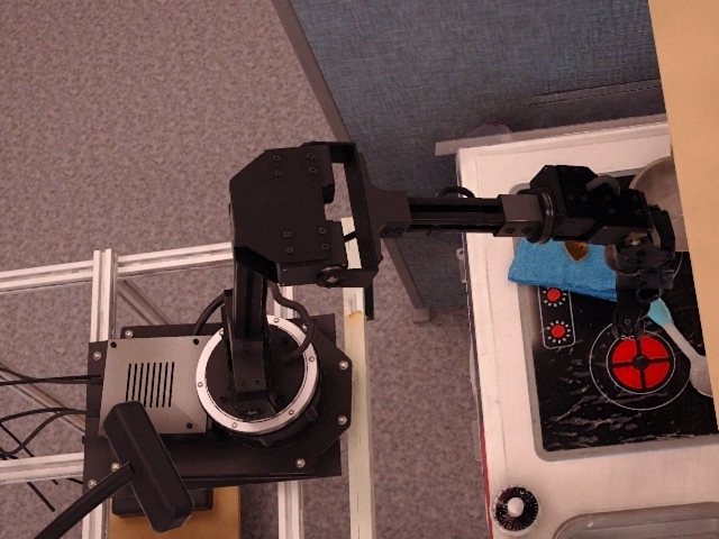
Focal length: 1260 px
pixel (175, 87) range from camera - 217 centimetres.
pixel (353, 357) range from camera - 122 centimetres.
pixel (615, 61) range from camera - 129 centimetres.
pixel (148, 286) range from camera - 203 centimetres.
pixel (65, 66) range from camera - 223 centimetres.
